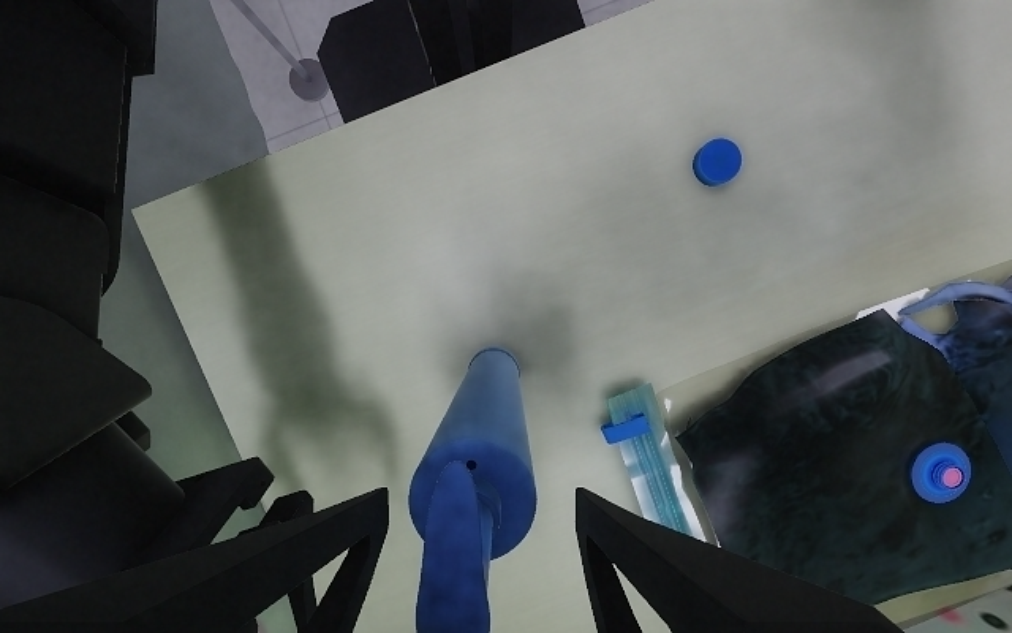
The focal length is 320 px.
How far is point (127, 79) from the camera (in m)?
0.18
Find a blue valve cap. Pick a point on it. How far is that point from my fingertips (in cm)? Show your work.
Where the fingertips would meet: pixel (482, 506), depth: about 10.7 cm
Blue valve cap: pixel (723, 155), depth: about 26.3 cm
Ahead = object depth - fingertip depth = 26.3 - 10.7 = 15.6 cm
Right of the fingertips: about 18.7 cm
Down from the fingertips: about -19.6 cm
Total distance = sqrt(ahead^2 + right^2 + down^2) = sqrt(15.6^2 + 18.7^2 + (-19.6)^2) = 31.3 cm
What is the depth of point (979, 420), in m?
0.27
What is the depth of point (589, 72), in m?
0.27
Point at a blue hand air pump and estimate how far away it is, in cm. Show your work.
Pixel: (484, 475)
Edges: (409, 489), (536, 489)
Apparent size = 536 - 409 = 127 px
Actual size: about 3.9 cm
Depth = focal length * actual size / apparent size = 320 * 3.9 / 127 = 9.8 cm
